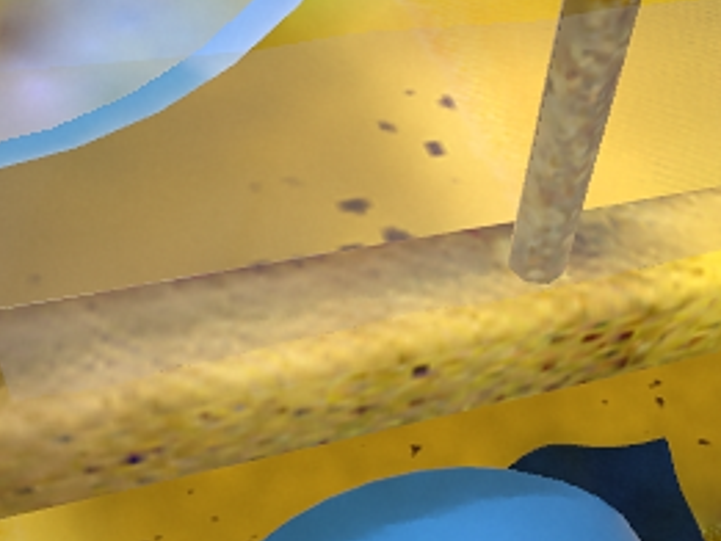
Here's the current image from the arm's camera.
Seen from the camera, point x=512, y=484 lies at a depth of 0.094 meters.
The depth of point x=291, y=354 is 0.065 meters.
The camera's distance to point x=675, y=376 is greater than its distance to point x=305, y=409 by 0.197 meters.
